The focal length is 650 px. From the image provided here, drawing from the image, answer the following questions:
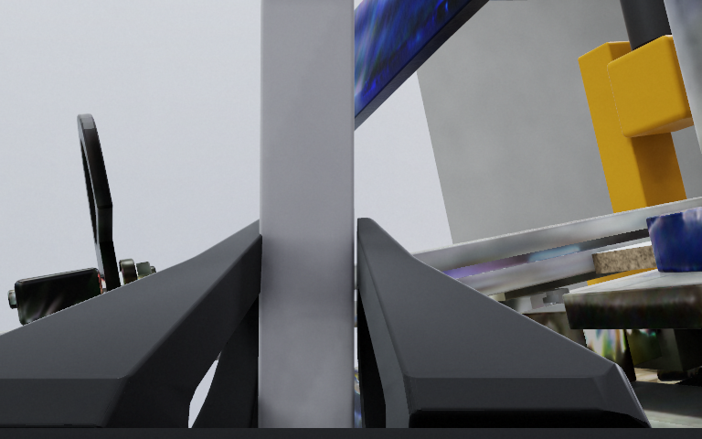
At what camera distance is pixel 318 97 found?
110 mm

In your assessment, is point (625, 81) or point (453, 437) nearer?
point (453, 437)

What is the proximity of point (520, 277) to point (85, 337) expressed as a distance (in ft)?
1.485

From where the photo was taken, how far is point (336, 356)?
0.355 ft

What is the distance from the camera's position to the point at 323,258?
0.357 ft

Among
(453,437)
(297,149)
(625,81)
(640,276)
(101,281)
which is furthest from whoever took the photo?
(625,81)

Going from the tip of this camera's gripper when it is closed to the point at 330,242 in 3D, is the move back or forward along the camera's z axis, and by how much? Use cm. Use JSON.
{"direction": "back", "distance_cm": 2.0}

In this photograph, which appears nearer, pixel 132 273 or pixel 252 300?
pixel 252 300

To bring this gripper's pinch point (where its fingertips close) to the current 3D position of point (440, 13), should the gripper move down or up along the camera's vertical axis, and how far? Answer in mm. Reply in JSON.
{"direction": "up", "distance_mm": 145}

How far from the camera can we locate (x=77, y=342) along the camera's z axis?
60mm

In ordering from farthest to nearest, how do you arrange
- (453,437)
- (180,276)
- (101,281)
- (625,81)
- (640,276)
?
(625,81) > (640,276) > (101,281) > (180,276) > (453,437)

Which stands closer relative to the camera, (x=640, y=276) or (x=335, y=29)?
(x=335, y=29)

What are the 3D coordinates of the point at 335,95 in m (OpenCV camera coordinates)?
(-0.003, -0.021, 0.110)

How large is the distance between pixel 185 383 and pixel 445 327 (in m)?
0.028

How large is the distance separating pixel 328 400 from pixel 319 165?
0.039m

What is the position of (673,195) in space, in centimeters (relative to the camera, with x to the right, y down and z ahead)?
(87.4, -6.6, 177.1)

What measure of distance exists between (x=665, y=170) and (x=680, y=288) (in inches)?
63.39

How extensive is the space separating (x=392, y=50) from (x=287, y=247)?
42.3 centimetres

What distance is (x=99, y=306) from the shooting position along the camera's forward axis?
0.071 metres

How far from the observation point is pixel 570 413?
0.050 m

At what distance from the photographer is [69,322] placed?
0.066m

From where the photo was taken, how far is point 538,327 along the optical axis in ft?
0.211

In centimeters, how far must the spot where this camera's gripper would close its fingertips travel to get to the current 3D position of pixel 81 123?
29.4

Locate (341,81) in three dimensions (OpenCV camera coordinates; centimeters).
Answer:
(-0.2, -2.3, 11.0)

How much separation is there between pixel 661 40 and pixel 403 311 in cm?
175.2

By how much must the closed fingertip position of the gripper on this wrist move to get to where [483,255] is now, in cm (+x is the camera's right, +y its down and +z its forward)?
(10.3, 2.1, 34.8)

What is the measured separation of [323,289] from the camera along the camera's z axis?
0.109 meters
